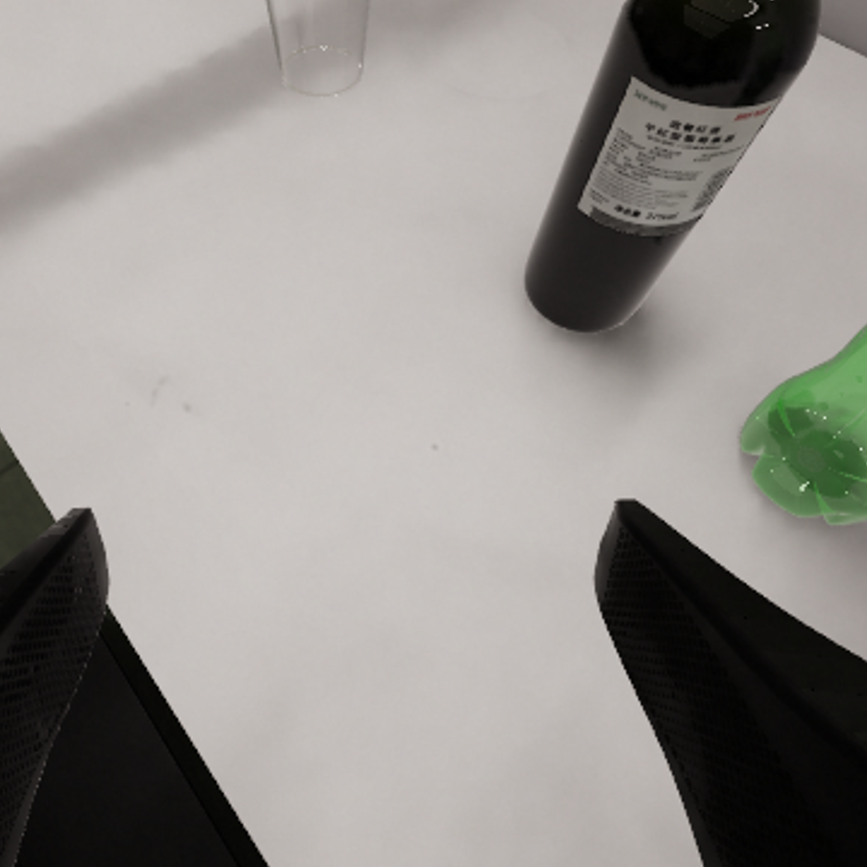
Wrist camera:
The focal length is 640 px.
Prompt: What left-right and up-down translation of the end effector aligns it with the dark wine bottle seen at <620, 196>, leaving depth alone? I need it in inches. Just the number. Count right and up as positive.
Response: +4.1, +1.7

Prompt: What left-right and up-down translation of the end effector aligns it with the transparent cup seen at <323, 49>, leaving depth alone? I need it in inches. Just the number. Positive means right and up.
Response: -0.5, +4.0

Prompt: What left-right and up-down translation of the end effector aligns it with the surface at <764, 569>, leaving depth alone? I need it in inches. Just the number. Use signs: + is right and up.
Response: +6.8, -4.0

Prompt: How far off are the gripper fingertips from the surface at <71, 345>? I need it in inches. Just the number.
Response: 9.4

Prompt: Measure the sideways offset of the surface at <75, 403> from the jaws. I need it in inches. Just the number. Use signs: + is right.
Response: -5.1

